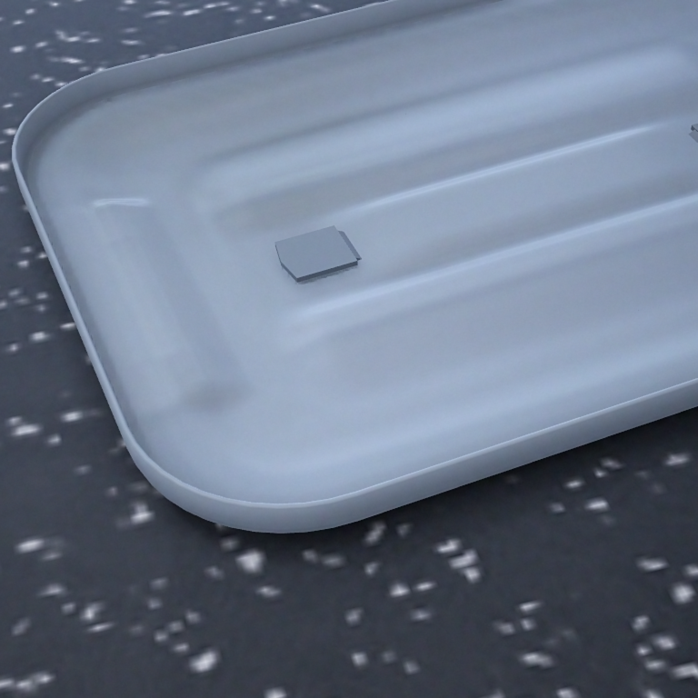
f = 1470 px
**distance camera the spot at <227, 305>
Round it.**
16 inches

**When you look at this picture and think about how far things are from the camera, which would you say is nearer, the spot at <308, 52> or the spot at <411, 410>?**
the spot at <411, 410>

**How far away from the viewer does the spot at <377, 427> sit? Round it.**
15 inches

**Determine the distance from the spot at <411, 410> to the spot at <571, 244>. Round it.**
3 inches

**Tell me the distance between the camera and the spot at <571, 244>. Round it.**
17 inches

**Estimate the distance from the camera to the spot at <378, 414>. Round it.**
15 inches

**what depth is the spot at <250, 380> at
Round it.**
15 inches

